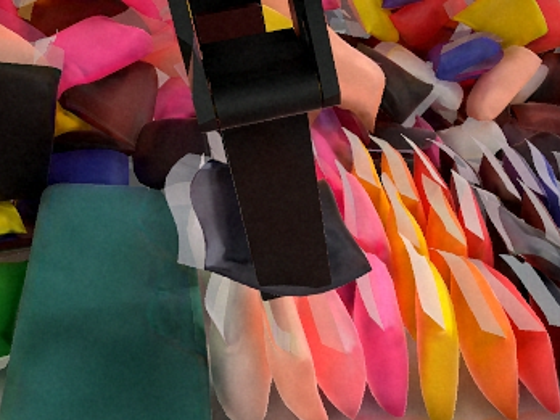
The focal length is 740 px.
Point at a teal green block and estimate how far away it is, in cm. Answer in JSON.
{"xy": [105, 287], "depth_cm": 29.1}
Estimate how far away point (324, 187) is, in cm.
28.1
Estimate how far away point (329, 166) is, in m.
0.380
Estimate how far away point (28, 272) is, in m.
0.290
